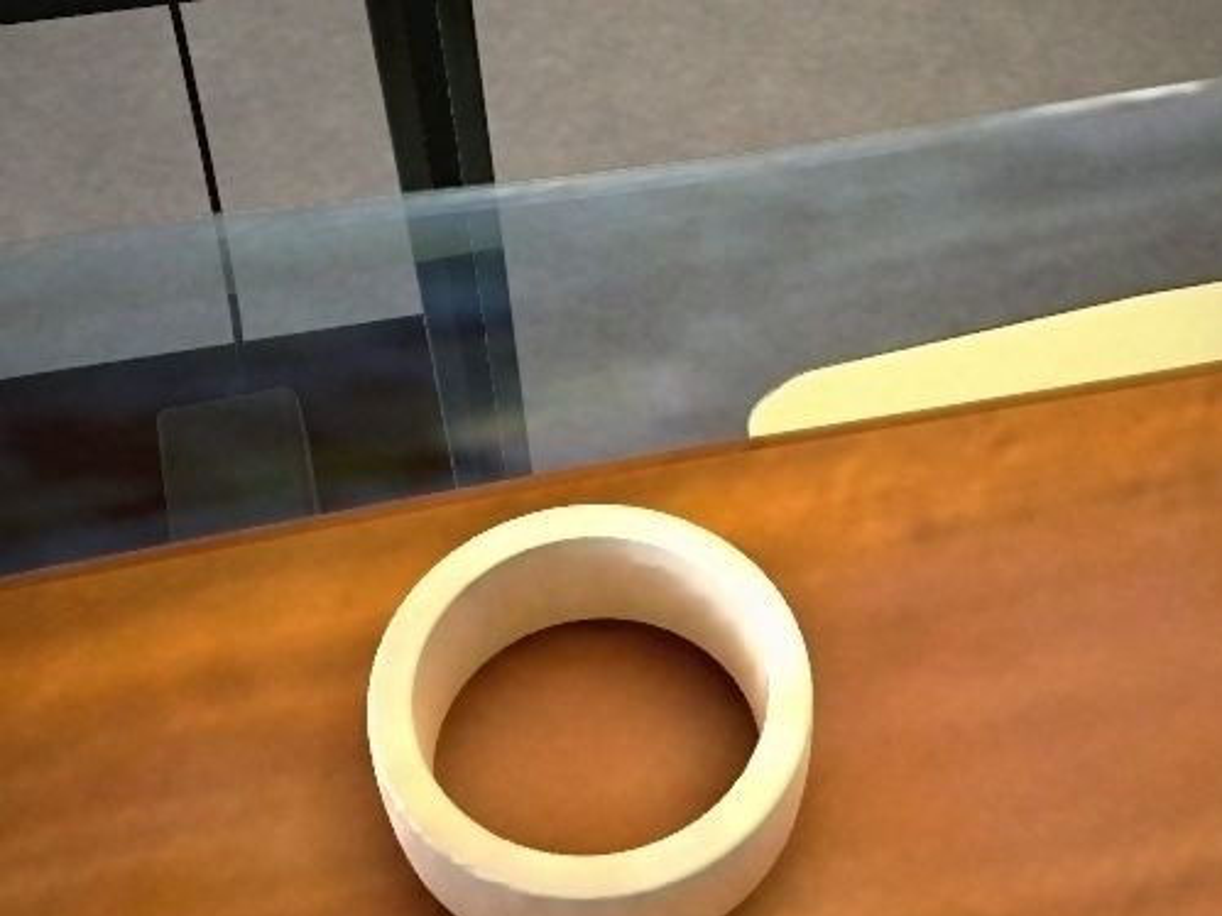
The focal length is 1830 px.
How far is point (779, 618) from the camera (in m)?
0.174
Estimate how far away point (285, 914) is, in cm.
17.2
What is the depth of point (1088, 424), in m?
0.208
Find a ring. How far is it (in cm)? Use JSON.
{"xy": [711, 591], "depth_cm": 17.8}
